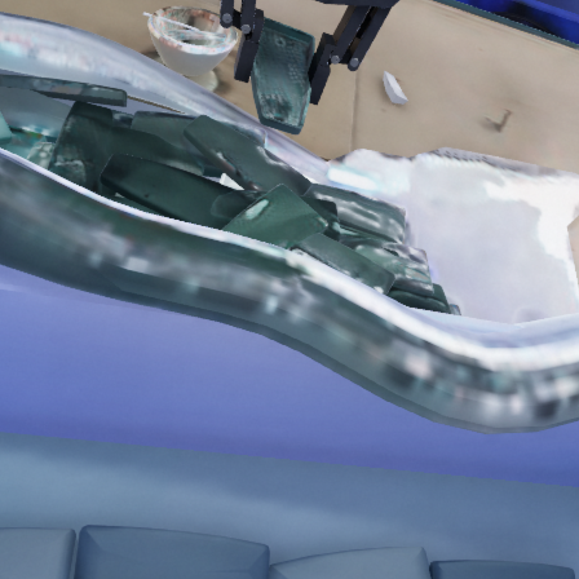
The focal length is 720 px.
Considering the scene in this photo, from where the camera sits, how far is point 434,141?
21.26 inches

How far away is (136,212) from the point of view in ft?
0.875

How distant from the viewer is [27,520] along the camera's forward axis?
0.324m

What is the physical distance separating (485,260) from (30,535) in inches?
12.49

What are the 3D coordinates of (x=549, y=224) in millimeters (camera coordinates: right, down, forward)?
(193, -48, 515)

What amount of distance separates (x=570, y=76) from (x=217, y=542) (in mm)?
528

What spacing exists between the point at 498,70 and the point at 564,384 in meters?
0.409

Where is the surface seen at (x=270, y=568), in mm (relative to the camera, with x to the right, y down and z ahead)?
(-7, 124, 322)

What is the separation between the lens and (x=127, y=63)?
447 millimetres

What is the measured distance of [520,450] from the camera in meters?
0.372

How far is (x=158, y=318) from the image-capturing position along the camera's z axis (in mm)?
275

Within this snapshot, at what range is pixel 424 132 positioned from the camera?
54.2 centimetres

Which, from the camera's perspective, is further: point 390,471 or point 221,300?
point 390,471

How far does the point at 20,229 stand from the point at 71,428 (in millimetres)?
142

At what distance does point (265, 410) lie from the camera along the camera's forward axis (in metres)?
0.337

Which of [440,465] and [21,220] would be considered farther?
[440,465]

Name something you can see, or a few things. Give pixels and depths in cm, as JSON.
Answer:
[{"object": "green cover", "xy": [287, 74], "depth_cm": 39.3}, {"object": "white plastic bag", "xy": [507, 210], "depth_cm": 51.1}]
